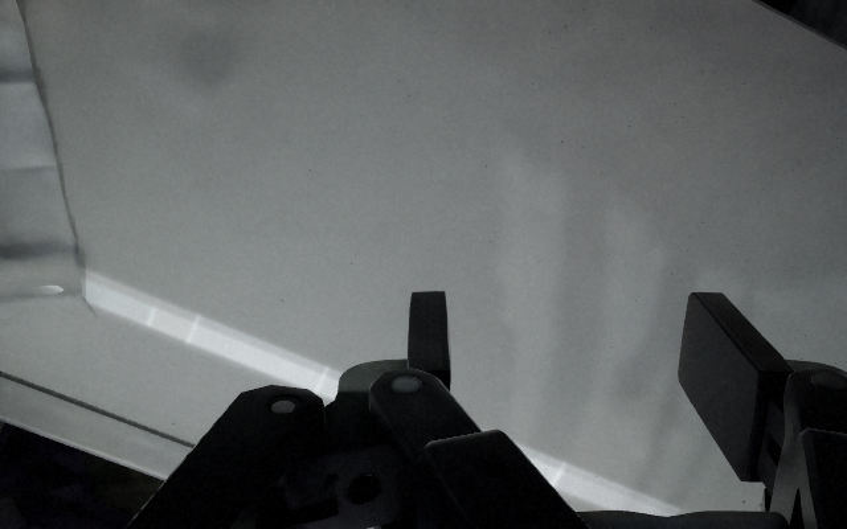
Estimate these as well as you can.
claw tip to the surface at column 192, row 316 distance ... 13.1 centimetres
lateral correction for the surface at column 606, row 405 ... right
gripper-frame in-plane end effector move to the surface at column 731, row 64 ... 5.9 centimetres right; 4.8 centimetres up
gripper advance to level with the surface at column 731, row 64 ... 7.4 centimetres
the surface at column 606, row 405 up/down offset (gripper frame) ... 6.4 centimetres down
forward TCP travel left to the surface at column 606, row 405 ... 7.5 centimetres
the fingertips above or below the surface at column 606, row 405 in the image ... above
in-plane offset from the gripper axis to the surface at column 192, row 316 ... 10.3 centimetres left; 3.1 centimetres down
